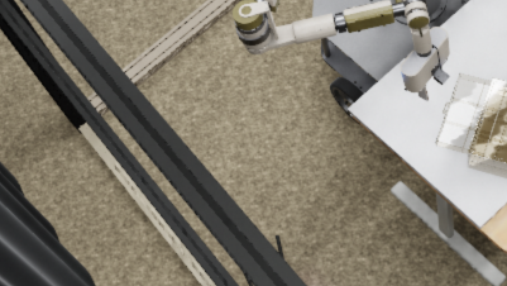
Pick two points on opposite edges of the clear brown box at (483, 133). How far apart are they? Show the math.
True size: about 24.9 cm
Edges: (474, 169), (499, 79)
Size in the image = sqrt((499 - 474)^2 + (169 - 79)^2) = 93 px
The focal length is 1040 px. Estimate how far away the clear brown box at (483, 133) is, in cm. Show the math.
Depth = focal length * true size / size in the image = 1040 * 24.9 / 93 = 278.5 cm
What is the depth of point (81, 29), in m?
1.291
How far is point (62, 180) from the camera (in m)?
3.716
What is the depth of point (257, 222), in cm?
347.3
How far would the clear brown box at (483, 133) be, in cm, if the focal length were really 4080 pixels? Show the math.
Depth = focal length * true size / size in the image = 4080 * 24.9 / 93 = 1092.4 cm
